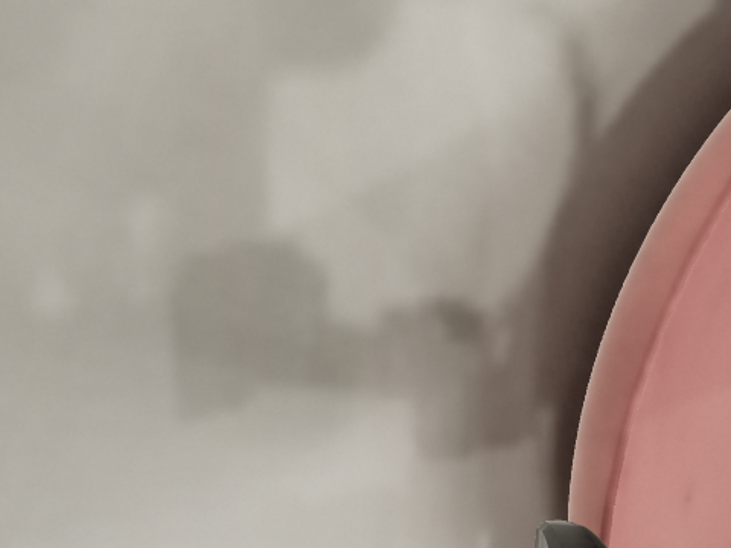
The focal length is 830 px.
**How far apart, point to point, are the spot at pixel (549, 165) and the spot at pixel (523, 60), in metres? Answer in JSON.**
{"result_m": 0.019}

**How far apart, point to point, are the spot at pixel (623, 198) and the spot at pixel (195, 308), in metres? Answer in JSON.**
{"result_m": 0.079}

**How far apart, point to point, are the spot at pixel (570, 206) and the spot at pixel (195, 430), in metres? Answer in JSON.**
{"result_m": 0.074}

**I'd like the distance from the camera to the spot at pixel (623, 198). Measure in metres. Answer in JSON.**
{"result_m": 0.150}

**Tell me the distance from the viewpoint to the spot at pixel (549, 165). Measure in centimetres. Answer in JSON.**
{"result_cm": 14.2}

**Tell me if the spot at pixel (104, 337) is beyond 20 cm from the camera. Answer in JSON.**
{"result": false}

